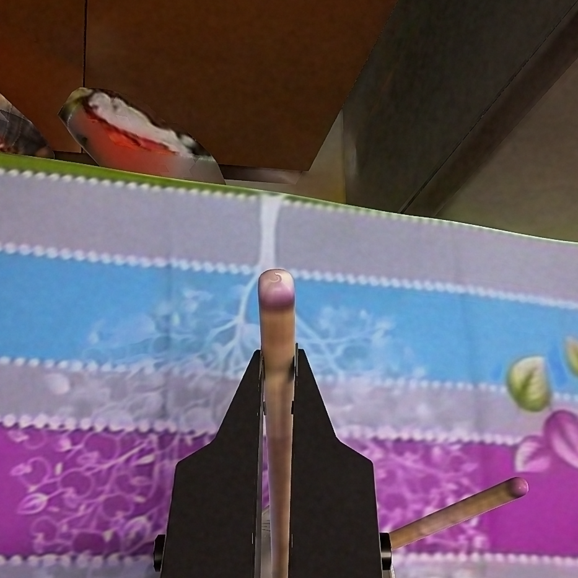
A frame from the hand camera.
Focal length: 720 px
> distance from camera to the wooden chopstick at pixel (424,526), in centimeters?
roughly 29.0 cm
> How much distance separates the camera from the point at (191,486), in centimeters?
roughly 10.7 cm
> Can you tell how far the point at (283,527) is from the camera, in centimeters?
roughly 21.7 cm
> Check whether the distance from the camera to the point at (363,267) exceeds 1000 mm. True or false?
false
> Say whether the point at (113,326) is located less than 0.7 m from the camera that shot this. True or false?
true
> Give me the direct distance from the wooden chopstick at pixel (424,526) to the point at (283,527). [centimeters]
roughly 9.5 cm
